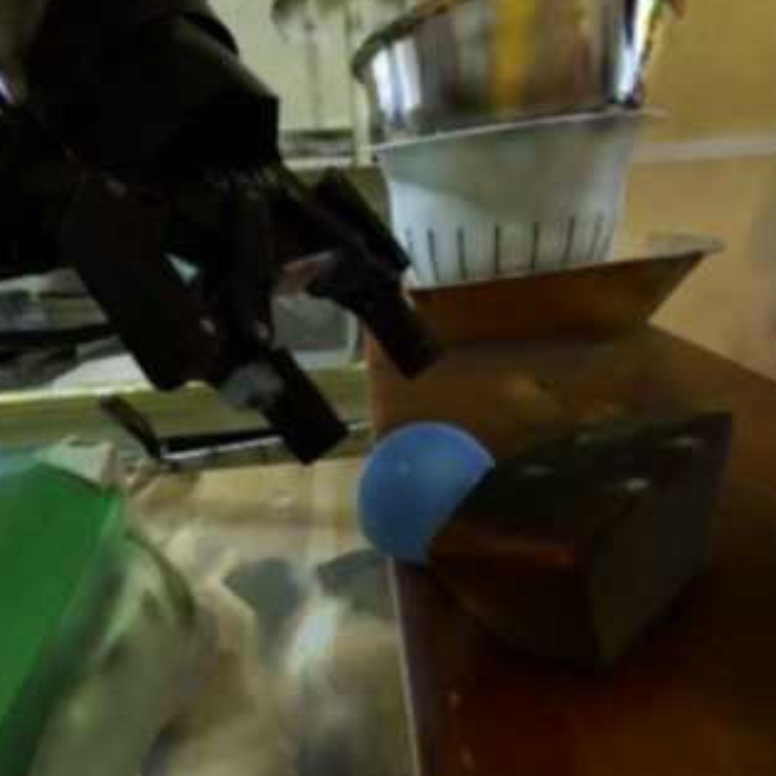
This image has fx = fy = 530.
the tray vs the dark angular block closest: dark angular block
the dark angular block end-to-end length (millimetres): 101
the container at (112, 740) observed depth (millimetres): 83
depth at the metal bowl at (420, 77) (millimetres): 382
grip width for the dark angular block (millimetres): 69
